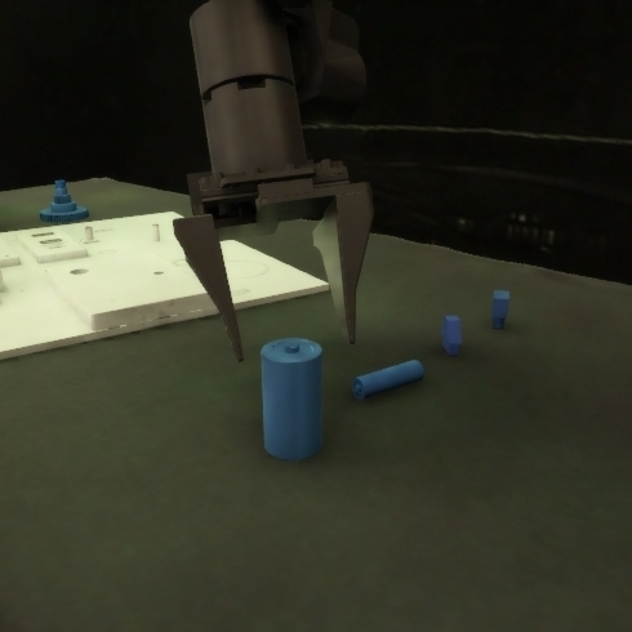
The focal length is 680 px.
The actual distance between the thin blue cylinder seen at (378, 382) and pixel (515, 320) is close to 7 inches.
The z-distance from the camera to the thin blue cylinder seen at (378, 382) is 17 inches.
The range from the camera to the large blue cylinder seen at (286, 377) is 14 inches.
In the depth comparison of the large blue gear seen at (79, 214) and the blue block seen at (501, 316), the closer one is the blue block.
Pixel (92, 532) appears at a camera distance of 12 inches.
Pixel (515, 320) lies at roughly 22 inches from the camera.
